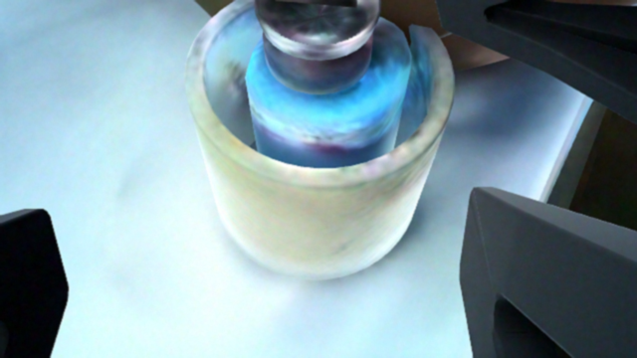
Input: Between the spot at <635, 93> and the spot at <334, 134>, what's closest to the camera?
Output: The spot at <635, 93>.
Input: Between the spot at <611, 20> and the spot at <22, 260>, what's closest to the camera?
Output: The spot at <22, 260>.
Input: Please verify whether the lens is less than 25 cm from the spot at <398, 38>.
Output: Yes.
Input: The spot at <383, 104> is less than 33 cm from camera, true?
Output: Yes.
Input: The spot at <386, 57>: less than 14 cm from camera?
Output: No.
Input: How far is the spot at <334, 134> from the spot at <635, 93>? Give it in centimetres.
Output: 8.7 cm.
